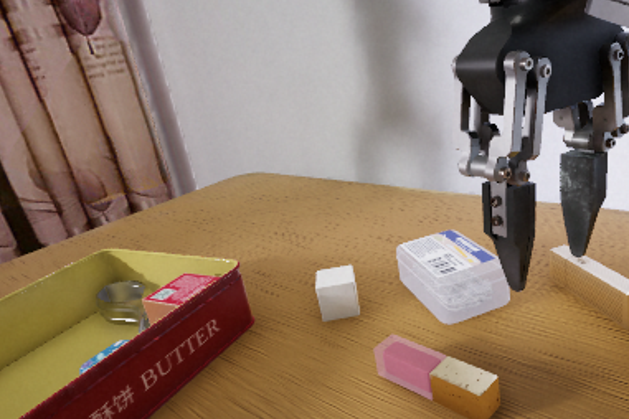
(1) length the pink lip gloss at [438, 385] please
(A) 0.08 m
(B) 0.04 m
(C) 0.01 m
(D) 0.02 m
Solution: A
(2) Which is at less depth: the white cube at [335, 291] or the pink lip gloss at [438, 385]?
(A) the pink lip gloss
(B) the white cube
Solution: A
(3) Could a parallel gripper set to 0.015 m close around the pink lip gloss at [438, 385]?
(A) No
(B) Yes
Solution: A
